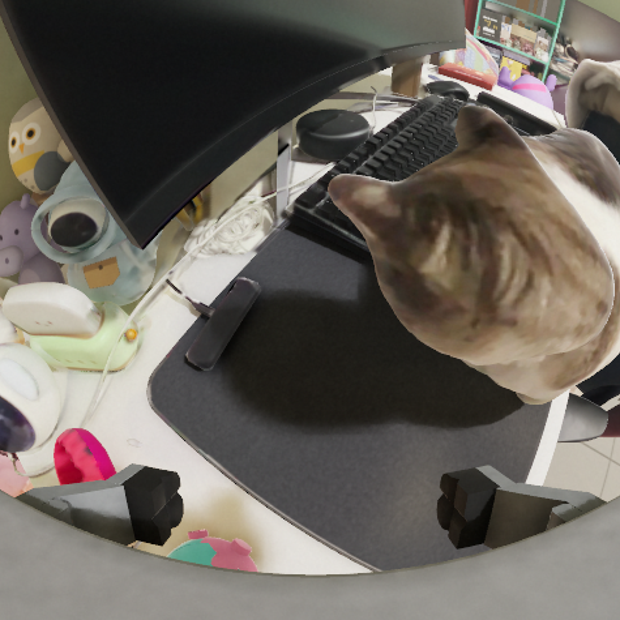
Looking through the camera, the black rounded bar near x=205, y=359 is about 23.3cm away.
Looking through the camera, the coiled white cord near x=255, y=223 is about 30.2cm away.
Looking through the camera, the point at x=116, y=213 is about 13.2cm away.
